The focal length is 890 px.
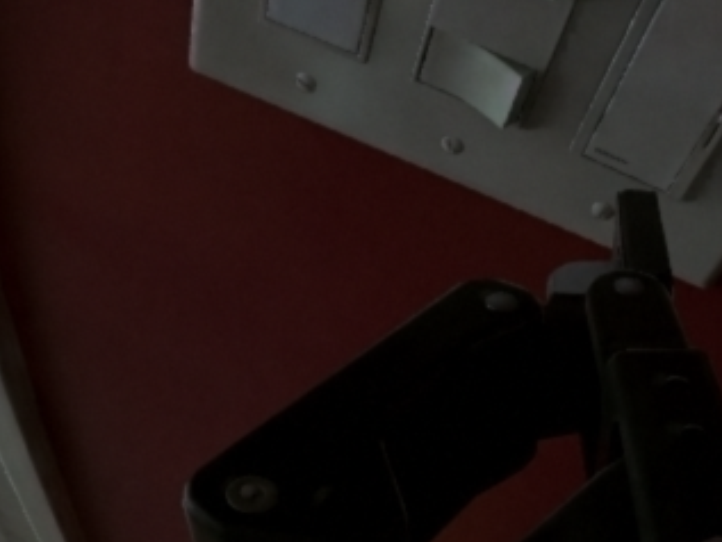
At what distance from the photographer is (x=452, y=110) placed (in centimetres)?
23.3

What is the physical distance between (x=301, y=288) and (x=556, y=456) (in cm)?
12.2

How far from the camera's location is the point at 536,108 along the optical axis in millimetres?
222

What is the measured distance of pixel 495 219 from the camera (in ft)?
0.88

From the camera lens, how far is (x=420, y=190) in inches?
10.66

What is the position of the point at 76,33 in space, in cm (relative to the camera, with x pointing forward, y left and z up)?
(28.4, 9.8, 7.8)

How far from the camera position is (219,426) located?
17.59 inches

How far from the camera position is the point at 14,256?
41.0 cm

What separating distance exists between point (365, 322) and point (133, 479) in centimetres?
29.8

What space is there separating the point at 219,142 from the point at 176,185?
0.04 m

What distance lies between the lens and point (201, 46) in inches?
9.98

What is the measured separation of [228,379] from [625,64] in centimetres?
25.9

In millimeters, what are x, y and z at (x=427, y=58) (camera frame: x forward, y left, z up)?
(224, -16, 55)

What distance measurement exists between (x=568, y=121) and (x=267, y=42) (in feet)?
0.28

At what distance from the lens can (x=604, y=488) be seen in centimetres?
8.9

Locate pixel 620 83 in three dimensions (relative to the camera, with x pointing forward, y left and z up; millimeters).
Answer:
(203, -61, 45)

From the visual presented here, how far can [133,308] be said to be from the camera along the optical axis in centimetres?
39.6
